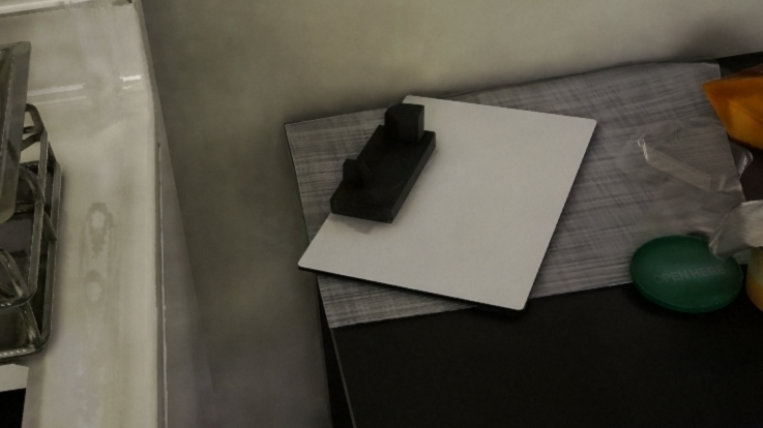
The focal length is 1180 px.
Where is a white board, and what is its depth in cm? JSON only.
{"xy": [489, 230], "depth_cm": 105.5}
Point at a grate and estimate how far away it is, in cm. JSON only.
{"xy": [32, 279], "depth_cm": 74.5}
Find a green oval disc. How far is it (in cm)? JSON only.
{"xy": [682, 264], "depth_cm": 99.3}
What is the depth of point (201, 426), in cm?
100.9
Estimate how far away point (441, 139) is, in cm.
118.7
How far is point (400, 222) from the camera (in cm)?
107.8
